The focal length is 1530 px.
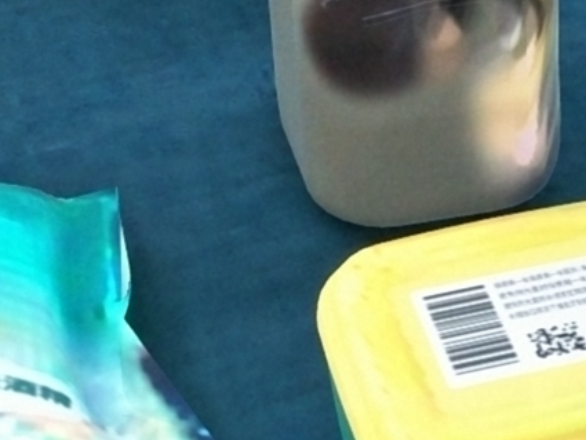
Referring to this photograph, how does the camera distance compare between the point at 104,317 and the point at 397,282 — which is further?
the point at 104,317

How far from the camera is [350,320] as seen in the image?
324 millimetres

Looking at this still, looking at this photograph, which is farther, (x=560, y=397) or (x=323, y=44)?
(x=323, y=44)

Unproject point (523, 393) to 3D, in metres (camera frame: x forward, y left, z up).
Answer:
(0.309, -0.047, -0.035)

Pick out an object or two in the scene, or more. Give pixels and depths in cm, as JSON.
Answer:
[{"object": "jar", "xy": [367, 79], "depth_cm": 40.0}]

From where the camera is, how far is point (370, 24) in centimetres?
39.1

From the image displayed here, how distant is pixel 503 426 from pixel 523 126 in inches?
5.37

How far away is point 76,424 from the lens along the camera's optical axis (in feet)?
1.164

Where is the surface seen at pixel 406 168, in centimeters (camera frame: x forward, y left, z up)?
(42.2, -3.1, 1.4)

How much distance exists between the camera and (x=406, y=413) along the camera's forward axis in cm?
30.6

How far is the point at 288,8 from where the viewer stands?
16.28 inches

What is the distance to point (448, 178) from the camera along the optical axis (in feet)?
1.401

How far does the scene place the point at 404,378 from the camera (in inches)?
12.31

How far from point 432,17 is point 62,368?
0.422ft

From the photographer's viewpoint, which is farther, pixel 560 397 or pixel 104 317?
pixel 104 317

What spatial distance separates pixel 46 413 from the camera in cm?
35.2

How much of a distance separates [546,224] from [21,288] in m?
0.130

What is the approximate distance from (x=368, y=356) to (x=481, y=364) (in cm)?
2.3
